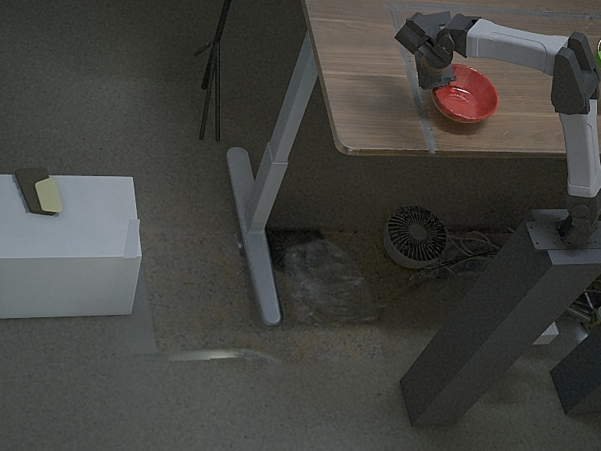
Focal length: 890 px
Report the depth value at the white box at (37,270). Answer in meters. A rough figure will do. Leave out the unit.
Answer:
2.3
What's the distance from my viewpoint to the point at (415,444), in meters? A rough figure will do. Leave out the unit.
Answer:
2.5
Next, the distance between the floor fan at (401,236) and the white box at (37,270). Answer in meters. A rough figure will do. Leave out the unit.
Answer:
1.1
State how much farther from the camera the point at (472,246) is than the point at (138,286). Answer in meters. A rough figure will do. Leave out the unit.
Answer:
0.4
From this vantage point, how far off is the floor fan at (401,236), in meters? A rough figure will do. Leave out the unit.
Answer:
2.8
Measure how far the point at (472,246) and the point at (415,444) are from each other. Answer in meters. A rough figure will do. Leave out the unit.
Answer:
0.8
